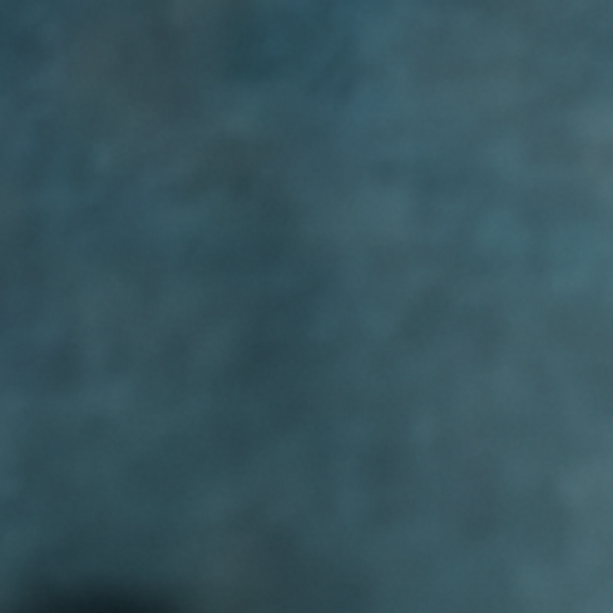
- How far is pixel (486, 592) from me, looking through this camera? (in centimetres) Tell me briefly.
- Looking through the camera, pixel (486, 592) is about 20.0 centimetres away.
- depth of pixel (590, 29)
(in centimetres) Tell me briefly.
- The z-distance from the camera to pixel (590, 29) is 22.6 centimetres.
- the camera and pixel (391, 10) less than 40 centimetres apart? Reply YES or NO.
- YES
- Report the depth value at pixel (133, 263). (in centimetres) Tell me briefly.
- Pixel (133, 263) is at a depth of 20.3 centimetres.
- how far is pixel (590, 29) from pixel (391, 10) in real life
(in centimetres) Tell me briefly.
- The segment joining pixel (391, 10) and pixel (590, 29) has a length of 3.7 centimetres.
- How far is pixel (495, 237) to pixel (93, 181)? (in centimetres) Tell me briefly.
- Pixel (495, 237) and pixel (93, 181) sit about 7.2 centimetres from each other.
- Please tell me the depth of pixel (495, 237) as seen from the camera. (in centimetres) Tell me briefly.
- Along the camera's viewing axis, pixel (495, 237) is 21.4 centimetres out.
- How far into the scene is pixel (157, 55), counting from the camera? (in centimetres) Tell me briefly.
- Measured from the camera, pixel (157, 55) is 21.2 centimetres away.
